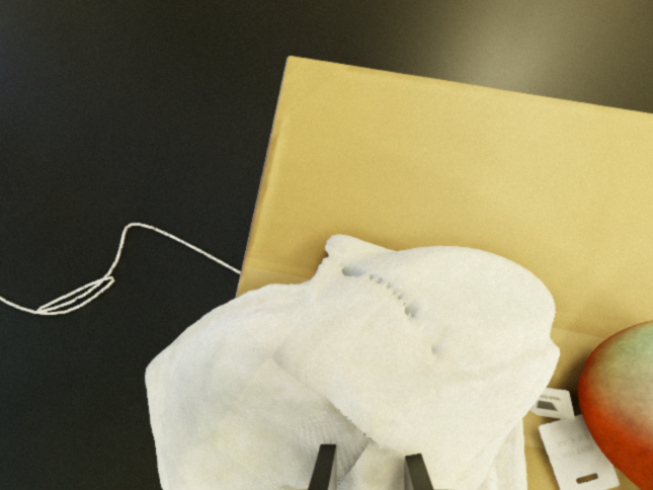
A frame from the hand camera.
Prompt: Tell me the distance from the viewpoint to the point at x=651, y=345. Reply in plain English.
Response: 126mm or so.

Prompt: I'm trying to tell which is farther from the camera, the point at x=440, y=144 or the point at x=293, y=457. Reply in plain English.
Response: It's the point at x=440, y=144.

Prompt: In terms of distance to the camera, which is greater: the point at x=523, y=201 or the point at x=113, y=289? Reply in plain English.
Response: It's the point at x=113, y=289.

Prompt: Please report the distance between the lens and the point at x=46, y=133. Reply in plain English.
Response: Somewhere near 563mm.

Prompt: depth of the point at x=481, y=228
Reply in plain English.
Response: That's 188mm.

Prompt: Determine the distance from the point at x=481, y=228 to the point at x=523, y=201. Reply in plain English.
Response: About 31mm.

